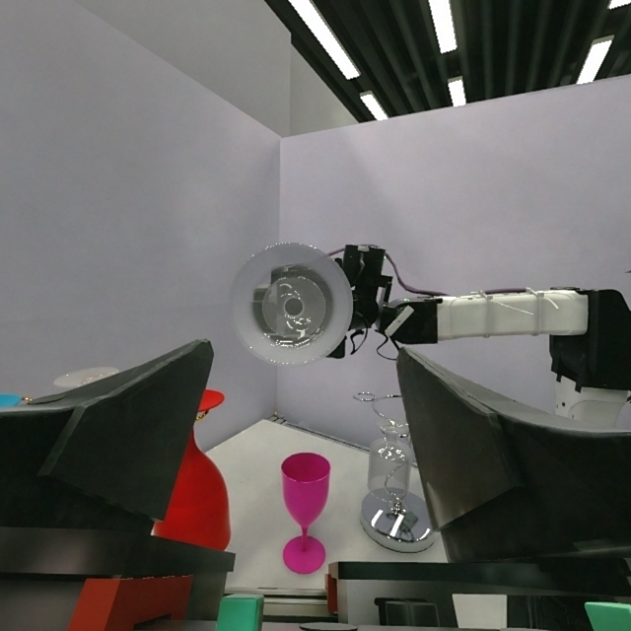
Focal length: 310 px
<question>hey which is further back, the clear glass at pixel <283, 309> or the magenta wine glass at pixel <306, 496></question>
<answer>magenta wine glass</answer>
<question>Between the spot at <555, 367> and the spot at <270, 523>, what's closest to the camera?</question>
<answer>spot at <555, 367></answer>
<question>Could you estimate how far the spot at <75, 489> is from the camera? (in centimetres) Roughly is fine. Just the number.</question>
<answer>7</answer>
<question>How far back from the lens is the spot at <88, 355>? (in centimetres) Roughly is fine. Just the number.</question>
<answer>59</answer>
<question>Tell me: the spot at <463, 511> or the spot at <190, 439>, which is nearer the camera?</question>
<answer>spot at <463, 511></answer>
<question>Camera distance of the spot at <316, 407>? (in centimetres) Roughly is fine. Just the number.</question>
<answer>104</answer>
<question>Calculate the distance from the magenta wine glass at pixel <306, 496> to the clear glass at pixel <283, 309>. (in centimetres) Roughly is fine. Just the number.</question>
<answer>38</answer>
